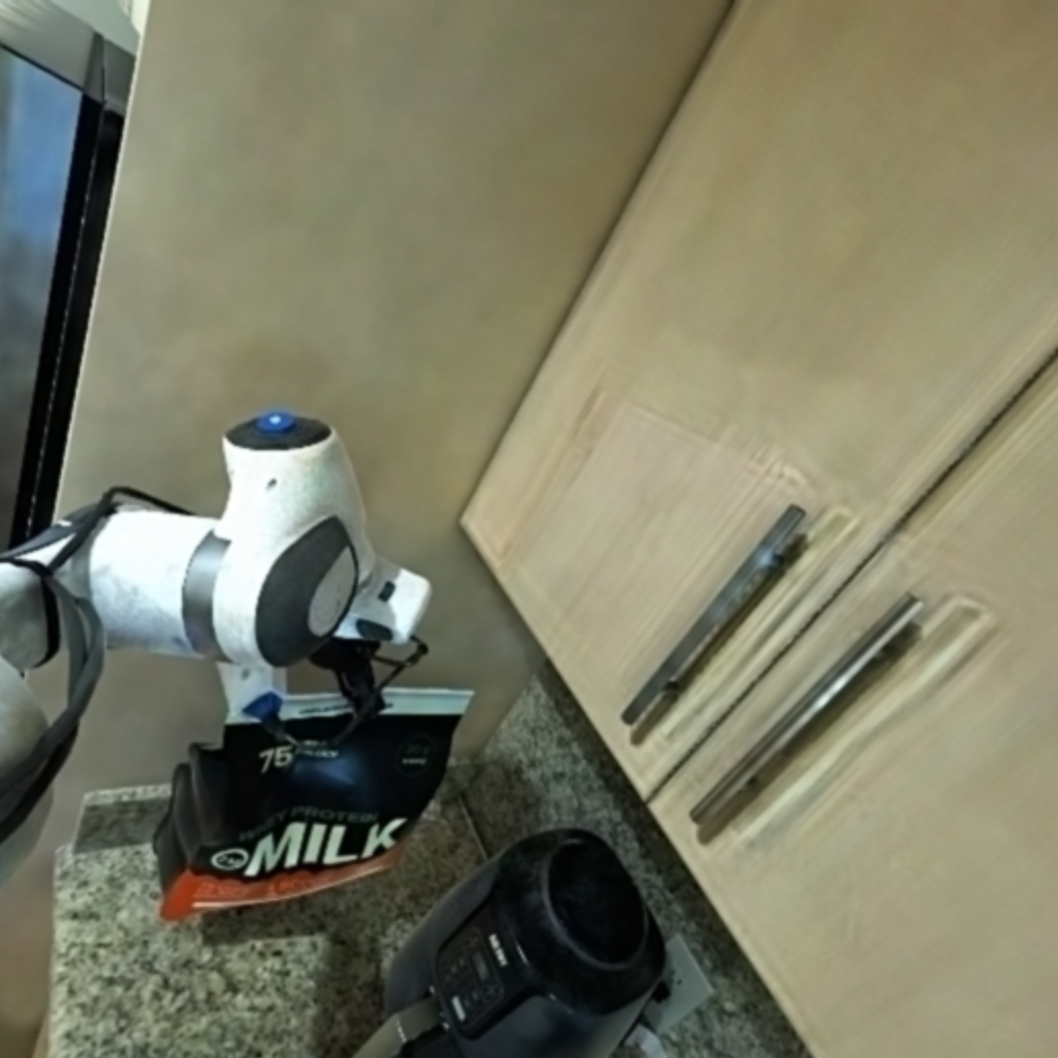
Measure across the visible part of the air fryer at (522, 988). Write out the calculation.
Real size ≈ 26.9 cm
Edge pixels: (442, 1012), (664, 947)
Size in pixels = √((664 − 442)² + (1012 − 947)²) = 231 px
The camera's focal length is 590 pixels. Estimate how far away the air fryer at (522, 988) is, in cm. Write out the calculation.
Distance = focal length × real size ÷ size in pixels = 590 × 26.9 ÷ 231 = 68.7 cm
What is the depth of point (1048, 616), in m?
0.309
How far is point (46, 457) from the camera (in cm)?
50.5
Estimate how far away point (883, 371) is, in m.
0.382
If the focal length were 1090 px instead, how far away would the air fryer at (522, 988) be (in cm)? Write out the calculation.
Distance = focal length × real size ÷ size in pixels = 1090 × 26.9 ÷ 231 = 126.9 cm
